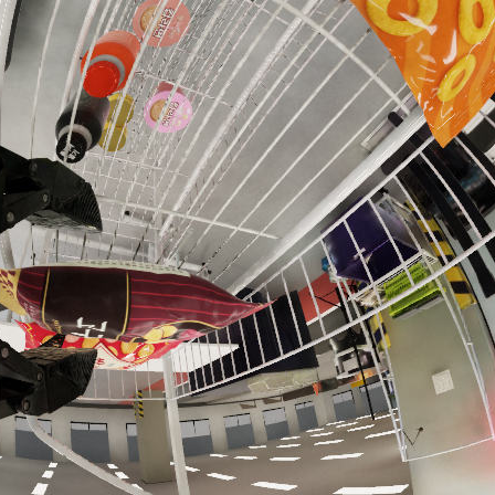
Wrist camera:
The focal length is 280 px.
**Looking at the wrist camera feed, what's the up/down separation between the white wire rack at [287, 240] and the gripper's pointing line? Use a full sentence.**
In the tool frame, the up-or-down offset from the tool line to the white wire rack at [287, 240] is 2 in up.

**State whether the white wire rack at [287, 240] appears left or right of the gripper. Use a full sentence.**
Measured against the claw, the white wire rack at [287, 240] lies right.

**Would moving the gripper 3 in in its pointing direction leave it still before the surface at [82, 117]? Reply YES or NO.**
NO

**depth from camera for the white wire rack at [287, 240]
Use a full sentence.**
The distance between the lens and the white wire rack at [287, 240] is 10 in.

**The surface at [165, 362]: how far in front of the fingers, along the direction the hand points? Use a full sentence.**
Along where the gripper points, the separation between its tips and the surface at [165, 362] is 12 in.

